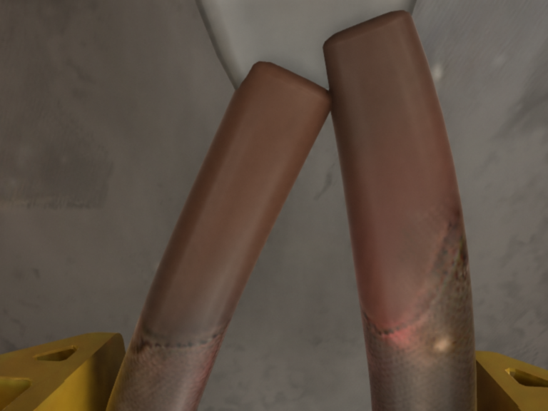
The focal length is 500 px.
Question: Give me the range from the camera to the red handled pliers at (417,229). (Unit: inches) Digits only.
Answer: 2.2

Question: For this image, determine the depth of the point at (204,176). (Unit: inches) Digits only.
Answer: 2.3

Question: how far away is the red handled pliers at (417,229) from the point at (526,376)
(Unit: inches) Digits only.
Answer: 1.7

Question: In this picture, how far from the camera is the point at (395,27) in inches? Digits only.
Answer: 2.0

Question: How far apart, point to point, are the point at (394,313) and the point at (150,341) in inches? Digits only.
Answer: 1.3

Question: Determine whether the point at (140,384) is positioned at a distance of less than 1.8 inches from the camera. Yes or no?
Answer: No.

